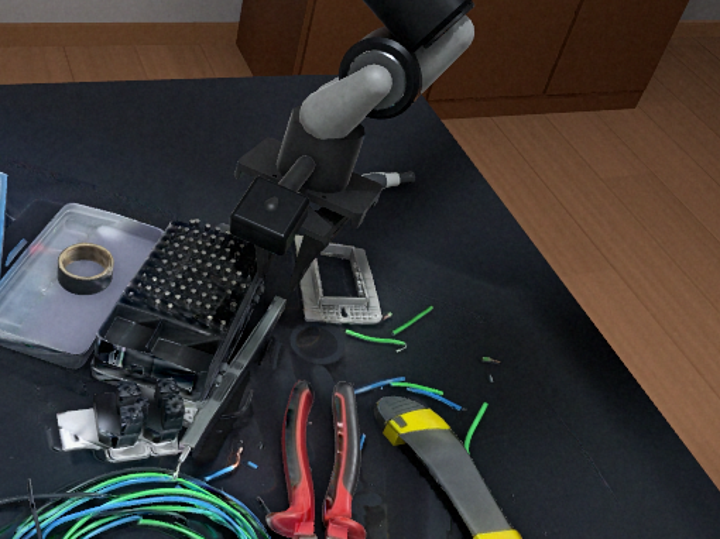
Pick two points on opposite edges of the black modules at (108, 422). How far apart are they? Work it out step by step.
True size ≈ 9.7 cm
Edge pixels: (57, 427), (196, 415)
Apparent size = √((196 - 57)² + (427 - 415)²) = 140 px
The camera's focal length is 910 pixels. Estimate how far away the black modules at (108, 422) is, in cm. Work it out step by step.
Depth = focal length × true size / apparent size = 910 × 9.7 / 140 = 63.0 cm
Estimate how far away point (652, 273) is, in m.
2.25
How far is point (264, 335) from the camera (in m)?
0.74
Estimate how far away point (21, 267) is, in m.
0.74
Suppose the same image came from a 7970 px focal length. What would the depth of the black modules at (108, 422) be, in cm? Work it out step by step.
Depth = focal length × true size / apparent size = 7970 × 9.7 / 140 = 552.2 cm
